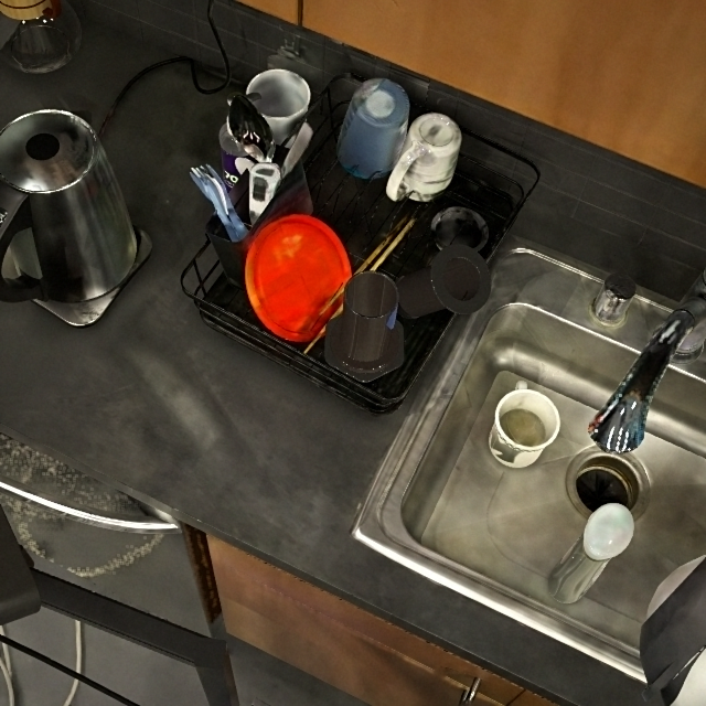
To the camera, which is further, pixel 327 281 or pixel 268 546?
pixel 327 281

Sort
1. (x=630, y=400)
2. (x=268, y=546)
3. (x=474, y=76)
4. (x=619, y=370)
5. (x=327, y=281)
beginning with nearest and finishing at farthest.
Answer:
(x=474, y=76) < (x=630, y=400) < (x=268, y=546) < (x=327, y=281) < (x=619, y=370)

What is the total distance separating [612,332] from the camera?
1.432 metres

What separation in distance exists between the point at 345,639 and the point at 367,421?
39.7cm

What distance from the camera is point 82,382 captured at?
1.358 m

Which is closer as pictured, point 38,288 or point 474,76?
point 474,76

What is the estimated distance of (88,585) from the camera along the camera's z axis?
210.7 centimetres

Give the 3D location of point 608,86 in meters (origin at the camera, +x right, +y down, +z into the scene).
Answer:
(0.205, -0.214, 0.873)

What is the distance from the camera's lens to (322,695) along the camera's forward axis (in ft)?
6.692

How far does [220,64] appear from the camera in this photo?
5.168ft

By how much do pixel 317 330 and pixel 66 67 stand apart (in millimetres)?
580

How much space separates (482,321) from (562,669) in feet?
1.477

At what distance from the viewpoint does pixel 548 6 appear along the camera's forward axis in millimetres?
833

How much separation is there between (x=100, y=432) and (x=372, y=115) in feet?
1.695

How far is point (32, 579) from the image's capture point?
2.677 ft

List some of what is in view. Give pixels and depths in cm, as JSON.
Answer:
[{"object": "orange-red plate", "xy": [302, 245], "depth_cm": 135.0}, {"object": "dark grey cup", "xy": [368, 335], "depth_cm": 125.5}, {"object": "steel electric kettle", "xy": [51, 162], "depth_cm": 121.2}, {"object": "white cup", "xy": [520, 448], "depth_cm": 140.1}, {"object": "large chrome faucet", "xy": [630, 398], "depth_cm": 116.7}, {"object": "clear bottle", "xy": [603, 536], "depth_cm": 121.3}]

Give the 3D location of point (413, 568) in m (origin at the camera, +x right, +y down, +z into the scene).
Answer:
(0.071, 0.253, 1.273)

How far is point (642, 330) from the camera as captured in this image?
143.7cm
